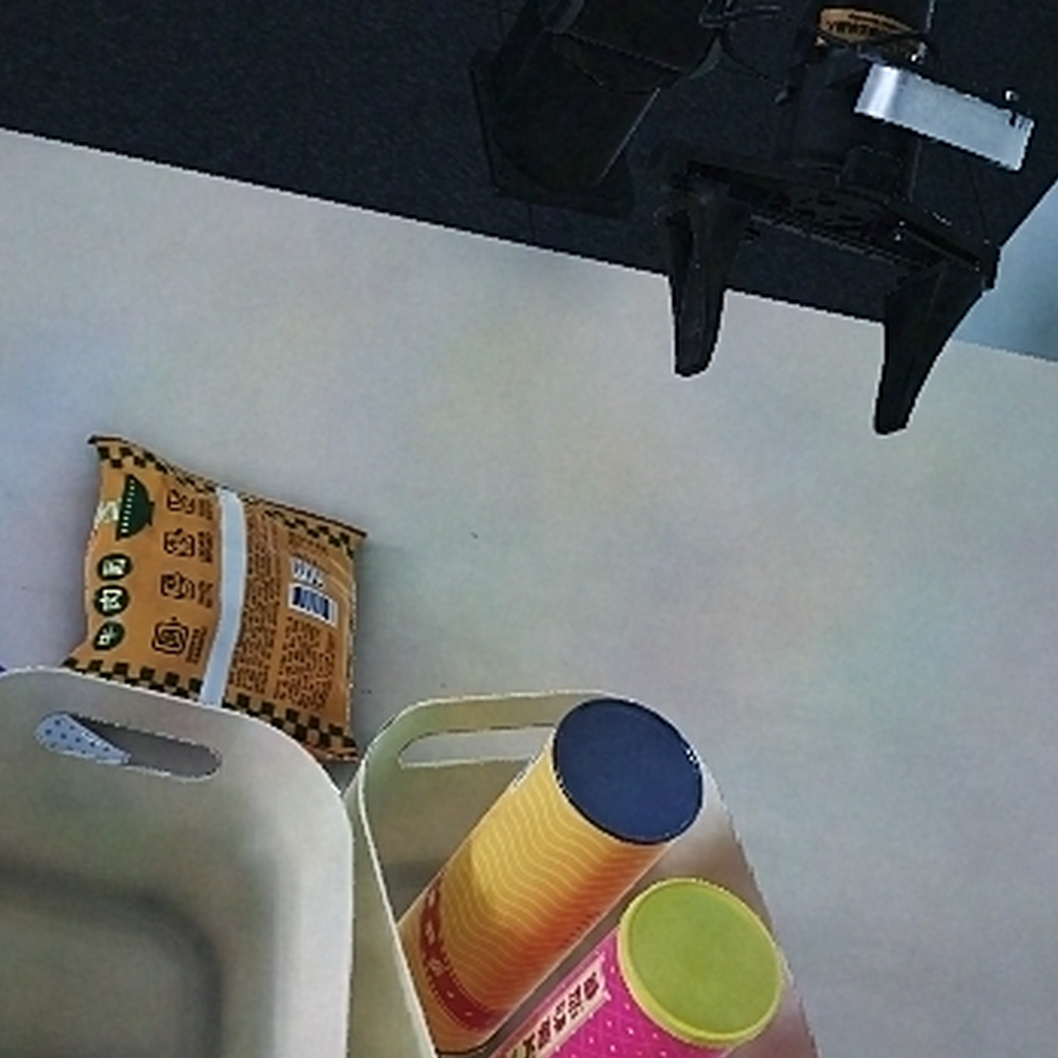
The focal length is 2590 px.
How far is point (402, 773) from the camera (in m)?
1.148
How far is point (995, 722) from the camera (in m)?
1.458
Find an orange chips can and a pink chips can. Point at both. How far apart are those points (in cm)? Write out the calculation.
Orange chips can: pixel (494, 943), depth ≈ 110.1 cm
Pink chips can: pixel (606, 1044), depth ≈ 101.7 cm
Gap across the image ≈ 5.5 cm
Depth gap = 110.1 - 101.7 = 8.4 cm
Distance = sqrt(gap across the image^2 + depth gap^2) = sqrt(5.5^2 + 8.4^2) = 10.0 cm
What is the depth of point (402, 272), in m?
1.450
